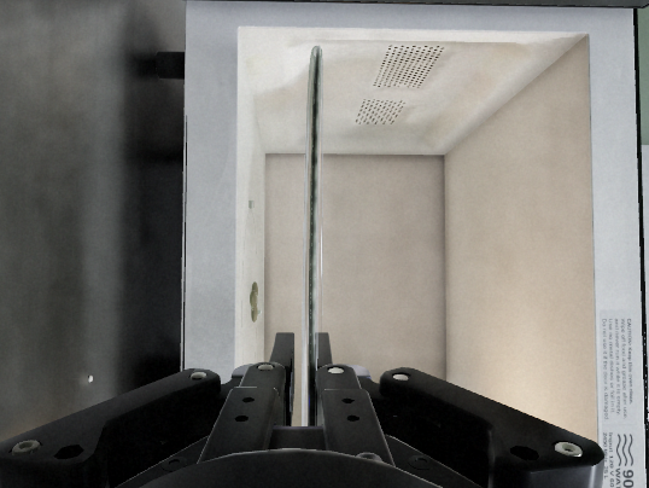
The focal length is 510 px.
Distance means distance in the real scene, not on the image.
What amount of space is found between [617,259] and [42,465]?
29.3cm

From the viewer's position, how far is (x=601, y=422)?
0.932 feet

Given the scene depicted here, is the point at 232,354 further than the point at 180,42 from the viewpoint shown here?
No

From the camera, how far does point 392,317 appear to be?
56.0cm

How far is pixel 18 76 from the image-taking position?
6.00 inches

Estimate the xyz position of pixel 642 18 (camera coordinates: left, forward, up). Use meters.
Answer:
(-0.290, 0.486, 0.205)

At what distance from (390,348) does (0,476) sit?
48.2 cm

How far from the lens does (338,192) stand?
567mm

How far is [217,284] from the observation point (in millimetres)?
277

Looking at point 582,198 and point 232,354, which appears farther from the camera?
point 582,198

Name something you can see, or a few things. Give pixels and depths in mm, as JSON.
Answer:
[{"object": "glass turntable", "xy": [316, 215], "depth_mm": 162}]

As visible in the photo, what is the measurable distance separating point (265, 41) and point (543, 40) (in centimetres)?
16.3

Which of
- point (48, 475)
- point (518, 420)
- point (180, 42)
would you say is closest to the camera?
point (48, 475)

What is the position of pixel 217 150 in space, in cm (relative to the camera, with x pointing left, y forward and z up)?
(5.9, 28.2, 5.1)

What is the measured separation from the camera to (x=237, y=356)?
0.932 ft

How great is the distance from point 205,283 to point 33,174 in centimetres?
12.7

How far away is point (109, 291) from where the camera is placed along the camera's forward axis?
0.744 feet

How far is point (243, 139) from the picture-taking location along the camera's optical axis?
31.7cm
